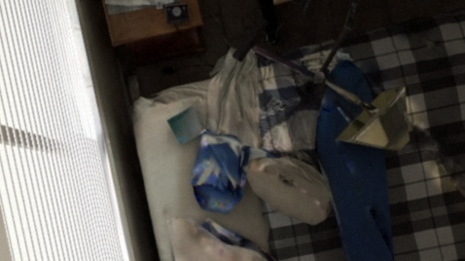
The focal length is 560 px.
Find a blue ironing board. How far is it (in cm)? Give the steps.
Location: (356, 203)
Edges: (329, 190), (386, 174)
Span in pixels = √((386 − 329)² + (190 − 174)²) = 59 px
Actual span ≈ 24.4 cm
Depth = focal length × actual span / span in pixels = 560 × 24.4 / 59 = 231.6 cm
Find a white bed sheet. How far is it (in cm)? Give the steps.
Location: (225, 108)
Edges: (229, 48), (234, 135)
Span in pixels = √((234 − 229)² + (135 − 48)²) = 87 px
Actual span ≈ 41.2 cm
Depth = focal length × actual span / span in pixels = 560 × 41.2 / 87 = 265.2 cm
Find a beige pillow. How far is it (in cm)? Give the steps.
Location: (291, 178)
Edges: (248, 169), (331, 204)
Span in pixels = √((331 − 248)² + (204 − 169)²) = 90 px
Actual span ≈ 38.2 cm
Depth = focal length × actual span / span in pixels = 560 × 38.2 / 90 = 237.7 cm
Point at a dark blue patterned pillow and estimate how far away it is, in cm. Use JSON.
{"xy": [230, 238], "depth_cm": 240.8}
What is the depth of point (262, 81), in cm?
246.3
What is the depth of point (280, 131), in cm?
242.6
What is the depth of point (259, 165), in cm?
222.7
